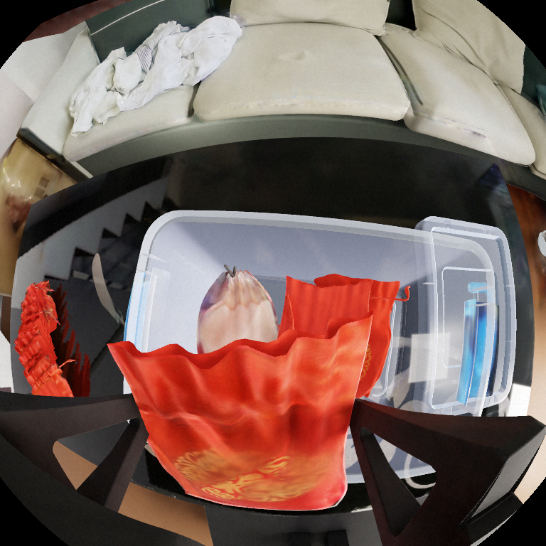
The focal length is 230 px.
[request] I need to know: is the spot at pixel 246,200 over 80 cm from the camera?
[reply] no
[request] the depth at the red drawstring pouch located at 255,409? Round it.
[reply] about 7 cm
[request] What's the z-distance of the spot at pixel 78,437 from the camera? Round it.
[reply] about 27 cm
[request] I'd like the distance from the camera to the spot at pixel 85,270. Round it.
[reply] about 33 cm
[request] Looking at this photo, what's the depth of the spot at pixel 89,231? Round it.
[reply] about 35 cm
